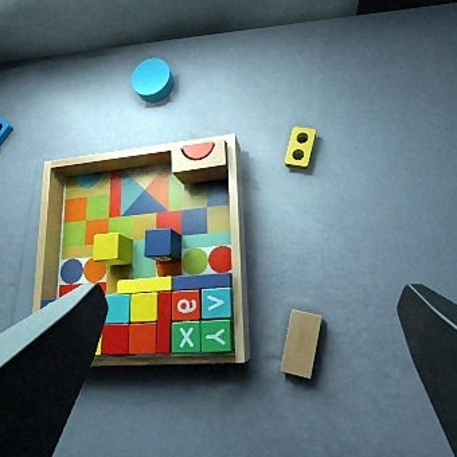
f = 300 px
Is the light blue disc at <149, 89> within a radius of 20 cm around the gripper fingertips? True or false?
false

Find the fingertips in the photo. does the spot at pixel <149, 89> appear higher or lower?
higher

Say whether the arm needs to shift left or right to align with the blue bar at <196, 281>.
left

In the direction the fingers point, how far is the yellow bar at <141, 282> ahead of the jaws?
17.0 cm

